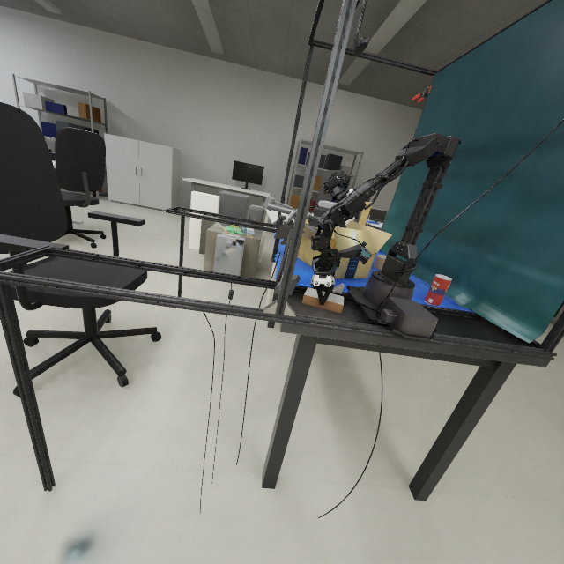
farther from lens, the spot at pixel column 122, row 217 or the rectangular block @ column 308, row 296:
spot at pixel column 122, row 217
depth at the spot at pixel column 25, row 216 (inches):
43.0
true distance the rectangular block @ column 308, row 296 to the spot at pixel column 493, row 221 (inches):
29.4
